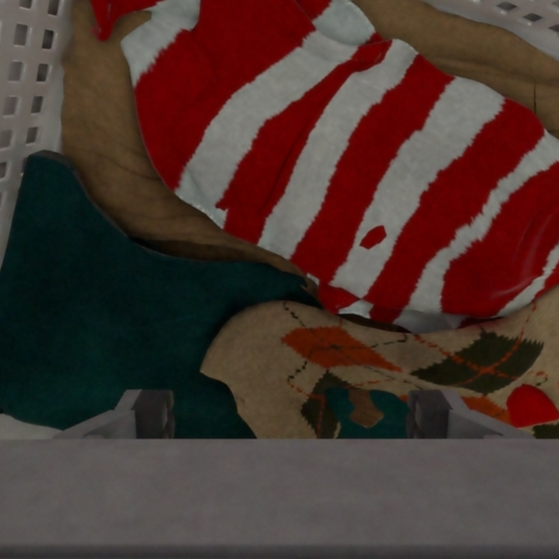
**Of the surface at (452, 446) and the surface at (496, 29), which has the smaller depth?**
The surface at (452, 446).

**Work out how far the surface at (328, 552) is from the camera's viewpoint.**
3.9 inches.

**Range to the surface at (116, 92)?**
6.4 inches.

